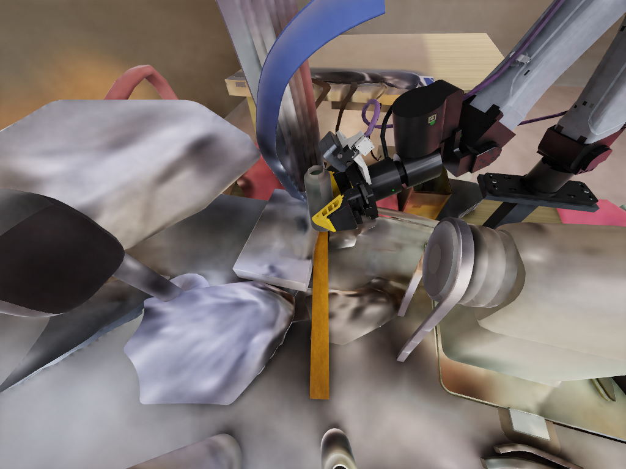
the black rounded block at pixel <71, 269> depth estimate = 180 mm.
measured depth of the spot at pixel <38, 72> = 1000 mm.
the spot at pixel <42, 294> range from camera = 167 mm.
